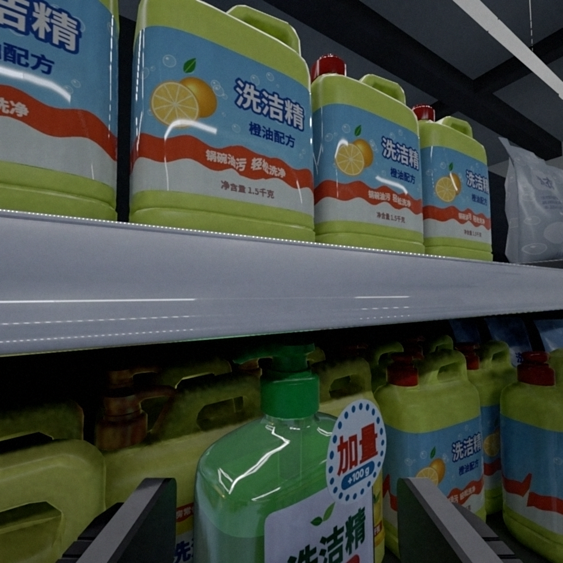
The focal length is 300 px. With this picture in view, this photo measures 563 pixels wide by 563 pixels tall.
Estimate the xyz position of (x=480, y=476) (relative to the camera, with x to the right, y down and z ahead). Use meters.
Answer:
(0.238, 0.233, 0.356)

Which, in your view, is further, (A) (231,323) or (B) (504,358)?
(B) (504,358)

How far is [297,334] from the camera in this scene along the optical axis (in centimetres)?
63.3

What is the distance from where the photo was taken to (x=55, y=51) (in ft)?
0.509

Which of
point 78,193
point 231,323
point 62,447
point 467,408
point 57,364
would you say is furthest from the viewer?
point 57,364

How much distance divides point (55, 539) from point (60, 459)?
0.035m

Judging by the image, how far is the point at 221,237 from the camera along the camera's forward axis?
4.58 inches

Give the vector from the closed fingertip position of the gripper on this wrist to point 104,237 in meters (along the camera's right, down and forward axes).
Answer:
(-0.056, -0.072, 0.021)

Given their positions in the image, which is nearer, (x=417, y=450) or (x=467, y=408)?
(x=417, y=450)

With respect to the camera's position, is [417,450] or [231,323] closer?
[231,323]

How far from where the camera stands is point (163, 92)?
0.185 meters

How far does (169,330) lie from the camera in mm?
87

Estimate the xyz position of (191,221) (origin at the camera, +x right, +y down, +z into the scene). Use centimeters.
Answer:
(-5.7, -3.7, 18.7)

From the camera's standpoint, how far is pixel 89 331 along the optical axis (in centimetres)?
7.8

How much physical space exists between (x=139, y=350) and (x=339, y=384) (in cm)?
31.5

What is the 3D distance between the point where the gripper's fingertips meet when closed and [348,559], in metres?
0.127

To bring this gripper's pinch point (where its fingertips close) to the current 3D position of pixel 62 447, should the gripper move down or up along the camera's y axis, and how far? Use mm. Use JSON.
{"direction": "down", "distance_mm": 18}

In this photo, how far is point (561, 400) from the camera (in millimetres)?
325

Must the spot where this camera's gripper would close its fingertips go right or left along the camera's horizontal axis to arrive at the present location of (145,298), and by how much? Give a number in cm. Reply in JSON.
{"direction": "left", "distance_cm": 4.1}

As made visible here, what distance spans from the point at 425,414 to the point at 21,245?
1.189 ft

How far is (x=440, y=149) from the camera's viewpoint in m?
0.344

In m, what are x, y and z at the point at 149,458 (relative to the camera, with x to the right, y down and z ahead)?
(-0.093, 0.124, 0.209)

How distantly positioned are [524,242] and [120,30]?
2.497ft

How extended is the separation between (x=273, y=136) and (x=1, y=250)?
18.8 centimetres

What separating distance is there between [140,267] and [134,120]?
0.497 ft

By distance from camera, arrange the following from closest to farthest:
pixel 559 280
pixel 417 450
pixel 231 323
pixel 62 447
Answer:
pixel 231 323 < pixel 62 447 < pixel 559 280 < pixel 417 450

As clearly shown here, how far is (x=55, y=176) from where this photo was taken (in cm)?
15.3
